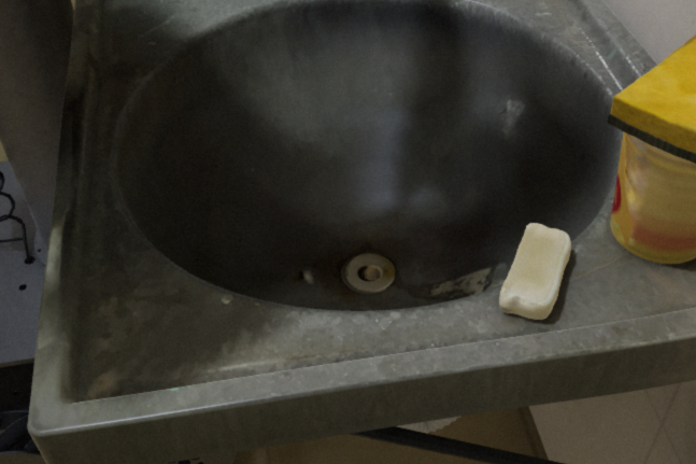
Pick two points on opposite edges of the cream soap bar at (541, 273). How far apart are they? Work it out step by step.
Actual size ≈ 3.8 cm
Edges: (512, 264), (561, 280)
Size in the image = √((561 − 512)² + (280 − 264)²) = 52 px
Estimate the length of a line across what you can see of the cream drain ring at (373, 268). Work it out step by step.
Actual size ≈ 5.8 cm
Edges: (345, 272), (397, 272)
Size in the image = 397 − 345 = 52 px
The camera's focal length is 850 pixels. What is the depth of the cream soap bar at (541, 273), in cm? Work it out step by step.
Depth = focal length × actual size ÷ size in the image = 850 × 3.8 ÷ 52 = 62.1 cm
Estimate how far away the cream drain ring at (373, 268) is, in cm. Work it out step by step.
Depth = focal length × actual size ÷ size in the image = 850 × 5.8 ÷ 52 = 94.8 cm
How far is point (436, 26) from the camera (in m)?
0.972
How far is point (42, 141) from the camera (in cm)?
119.4
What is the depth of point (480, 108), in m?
0.976
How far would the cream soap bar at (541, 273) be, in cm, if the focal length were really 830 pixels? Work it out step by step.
Depth = focal length × actual size ÷ size in the image = 830 × 3.8 ÷ 52 = 60.7 cm
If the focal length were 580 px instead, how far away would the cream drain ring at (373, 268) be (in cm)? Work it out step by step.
Depth = focal length × actual size ÷ size in the image = 580 × 5.8 ÷ 52 = 64.7 cm
